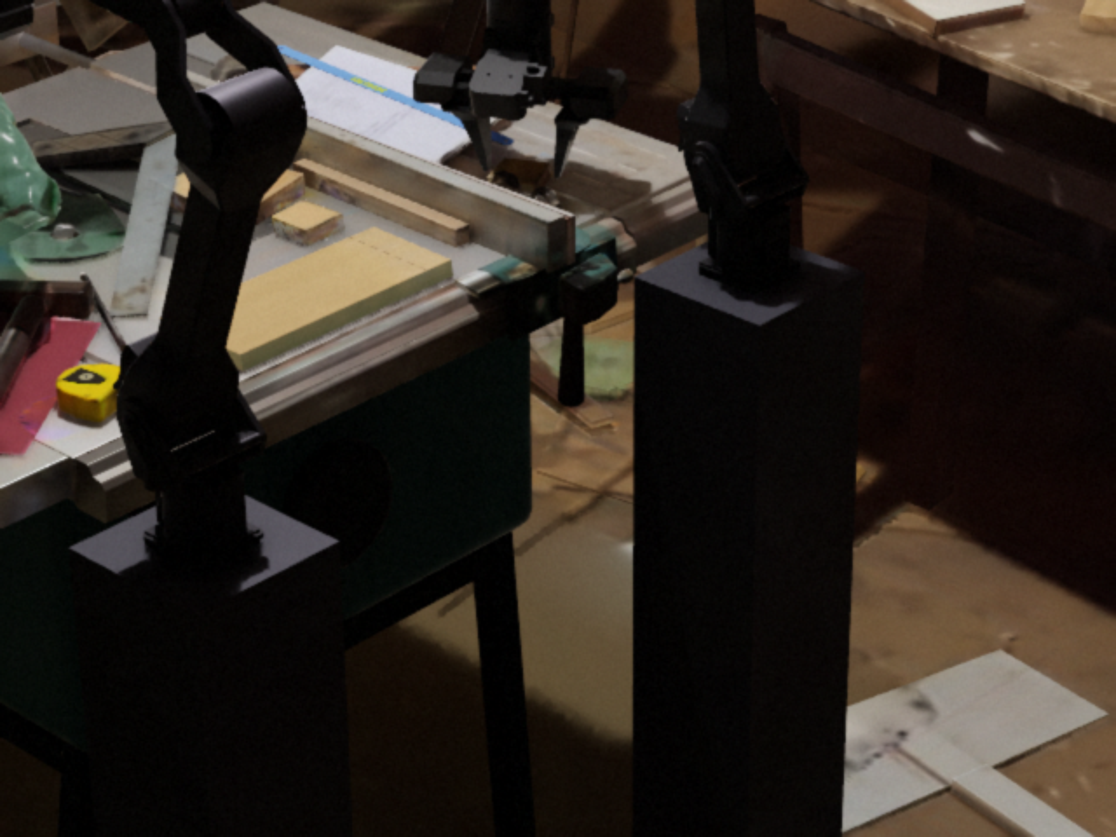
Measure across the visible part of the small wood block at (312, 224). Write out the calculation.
Actual size ≈ 5.5 cm
Opposite edges: (277, 212), (336, 232)
Apparent size = √((336 - 277)² + (232 - 212)²) = 62 px
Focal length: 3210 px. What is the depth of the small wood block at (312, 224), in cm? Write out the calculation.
Depth = focal length · actual size / apparent size = 3210 · 5.5 / 62 = 284.8 cm
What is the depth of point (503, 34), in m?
2.83
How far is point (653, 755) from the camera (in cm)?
295.9
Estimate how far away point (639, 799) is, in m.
3.00
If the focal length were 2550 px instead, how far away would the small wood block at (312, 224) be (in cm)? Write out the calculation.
Depth = focal length · actual size / apparent size = 2550 · 5.5 / 62 = 226.2 cm
